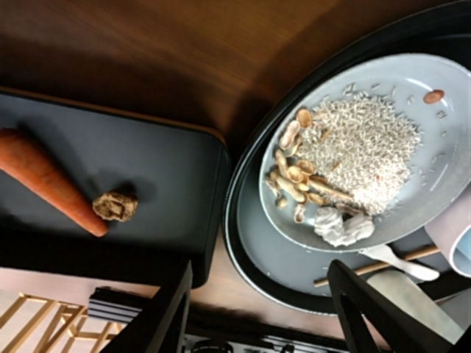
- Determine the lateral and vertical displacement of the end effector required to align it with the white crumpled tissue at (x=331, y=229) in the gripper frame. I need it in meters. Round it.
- You'd move 0.09 meters right and 0.04 meters down.
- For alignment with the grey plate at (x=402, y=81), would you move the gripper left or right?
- Right, that's it.
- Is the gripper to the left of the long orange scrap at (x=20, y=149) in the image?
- No
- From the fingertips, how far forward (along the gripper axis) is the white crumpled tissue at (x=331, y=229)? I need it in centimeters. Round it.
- Estimated 7 centimeters.
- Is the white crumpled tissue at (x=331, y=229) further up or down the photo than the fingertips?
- The white crumpled tissue at (x=331, y=229) is further up in the photo.
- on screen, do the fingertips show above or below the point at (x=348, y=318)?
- In the image, the fingertips are above the point at (x=348, y=318).
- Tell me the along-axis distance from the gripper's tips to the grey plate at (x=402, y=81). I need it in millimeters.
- About 93 millimeters.
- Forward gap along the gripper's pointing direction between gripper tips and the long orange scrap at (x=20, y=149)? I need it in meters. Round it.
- I'd say 0.08 meters.
